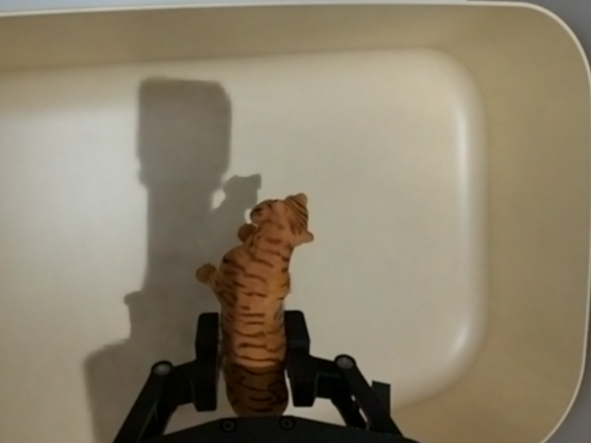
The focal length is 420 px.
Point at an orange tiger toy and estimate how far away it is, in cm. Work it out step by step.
Location: (248, 316)
Endpoints: (231, 407), (263, 201)
Apparent size = √((263 − 231)² + (407 − 201)²) = 208 px
Physical size ≈ 7.6 cm
Depth = focal length × physical size / apparent size = 420 × 7.6 / 208 = 15.3 cm
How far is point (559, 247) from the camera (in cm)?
24.8
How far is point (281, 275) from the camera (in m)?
0.143
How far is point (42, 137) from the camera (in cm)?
21.1
